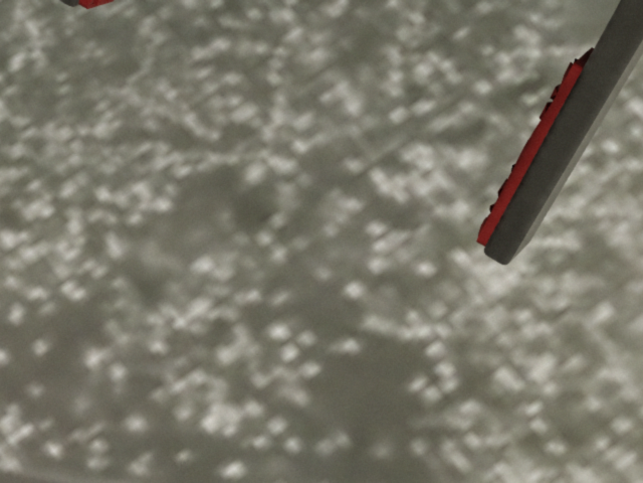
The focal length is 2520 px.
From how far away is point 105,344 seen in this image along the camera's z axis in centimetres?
118.3

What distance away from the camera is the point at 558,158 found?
18.32 inches

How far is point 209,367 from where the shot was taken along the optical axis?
118.0 centimetres

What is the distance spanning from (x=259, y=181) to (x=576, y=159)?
2.455ft

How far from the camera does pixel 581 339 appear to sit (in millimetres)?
1194

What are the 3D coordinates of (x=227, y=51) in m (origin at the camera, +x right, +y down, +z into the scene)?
(-0.046, -0.094, 1.246)

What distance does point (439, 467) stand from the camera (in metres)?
1.17

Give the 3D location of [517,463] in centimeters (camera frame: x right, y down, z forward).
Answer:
(9.1, 10.3, 116.8)

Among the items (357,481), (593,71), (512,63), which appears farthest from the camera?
(512,63)

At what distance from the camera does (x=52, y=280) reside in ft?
3.92

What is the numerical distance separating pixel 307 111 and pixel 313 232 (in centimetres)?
6.5

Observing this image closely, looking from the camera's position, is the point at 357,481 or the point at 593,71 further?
the point at 357,481

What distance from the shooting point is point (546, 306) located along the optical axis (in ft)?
3.94

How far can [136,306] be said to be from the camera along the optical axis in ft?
3.91

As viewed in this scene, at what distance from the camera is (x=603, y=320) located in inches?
47.17

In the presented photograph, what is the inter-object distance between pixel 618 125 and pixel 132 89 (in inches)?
9.43

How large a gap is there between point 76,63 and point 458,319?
0.23m

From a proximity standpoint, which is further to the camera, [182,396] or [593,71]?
[182,396]

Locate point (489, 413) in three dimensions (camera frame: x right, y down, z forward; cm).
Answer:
(7.9, 8.0, 117.7)

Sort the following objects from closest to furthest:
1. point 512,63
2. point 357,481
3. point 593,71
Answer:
point 593,71 < point 357,481 < point 512,63

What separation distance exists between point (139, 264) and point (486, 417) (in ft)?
0.59

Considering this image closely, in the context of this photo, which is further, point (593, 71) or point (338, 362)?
point (338, 362)
